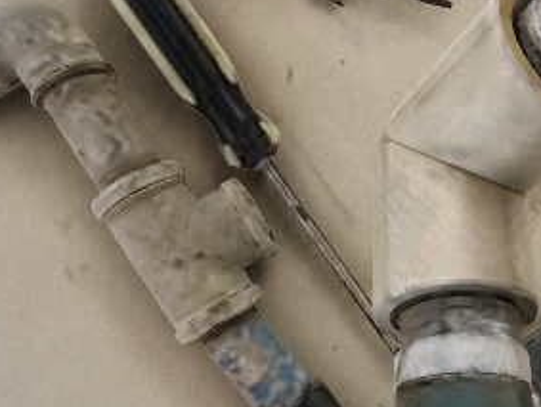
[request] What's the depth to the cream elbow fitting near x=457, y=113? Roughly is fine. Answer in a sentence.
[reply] It's 9 centimetres away.
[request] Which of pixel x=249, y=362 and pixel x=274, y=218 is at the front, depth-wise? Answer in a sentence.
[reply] It looks like pixel x=249, y=362 is nearer.
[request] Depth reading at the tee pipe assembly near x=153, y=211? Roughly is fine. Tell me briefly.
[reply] Depth: 19 centimetres.
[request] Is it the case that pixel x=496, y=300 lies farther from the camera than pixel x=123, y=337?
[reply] no
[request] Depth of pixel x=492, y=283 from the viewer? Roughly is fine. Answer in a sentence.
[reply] The camera is 8 centimetres from pixel x=492, y=283.
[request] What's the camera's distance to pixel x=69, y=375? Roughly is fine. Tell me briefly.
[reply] Somewhere near 22 centimetres.
